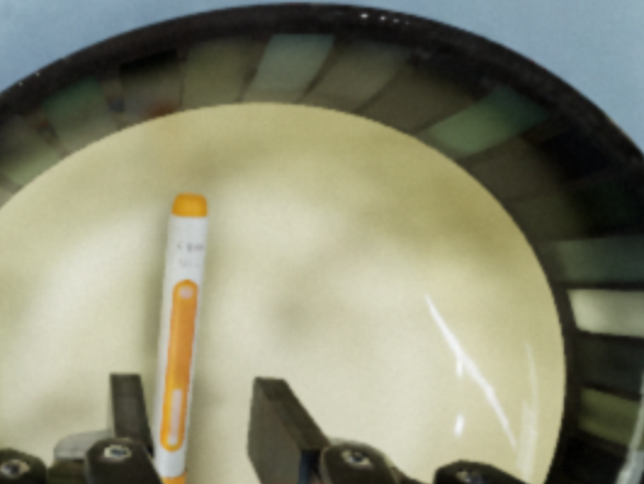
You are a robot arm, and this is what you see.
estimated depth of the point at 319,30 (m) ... 0.130
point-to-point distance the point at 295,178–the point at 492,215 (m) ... 0.045
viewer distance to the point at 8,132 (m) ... 0.115
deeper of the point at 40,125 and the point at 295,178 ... point at 295,178
